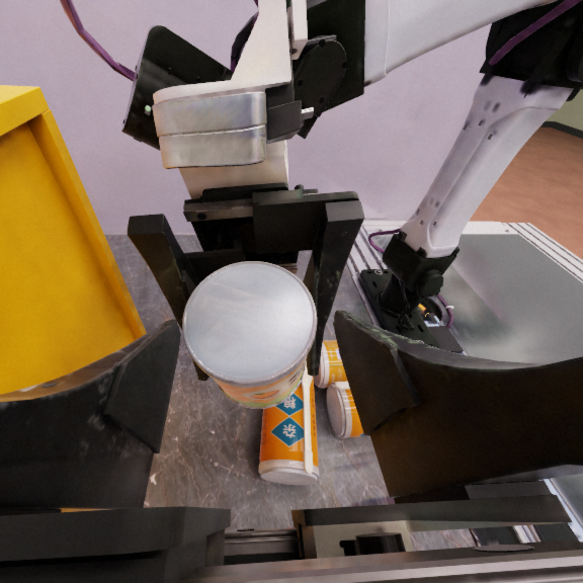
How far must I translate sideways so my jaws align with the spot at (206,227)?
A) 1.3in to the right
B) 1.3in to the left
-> B)
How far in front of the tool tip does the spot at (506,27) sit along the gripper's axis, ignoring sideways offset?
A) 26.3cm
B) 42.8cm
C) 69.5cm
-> A)
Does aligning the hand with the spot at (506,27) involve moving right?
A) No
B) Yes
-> B)
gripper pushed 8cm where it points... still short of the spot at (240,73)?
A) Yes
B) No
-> B)
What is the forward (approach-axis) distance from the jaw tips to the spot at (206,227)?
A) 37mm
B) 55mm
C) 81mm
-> C)
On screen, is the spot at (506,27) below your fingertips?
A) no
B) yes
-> A)
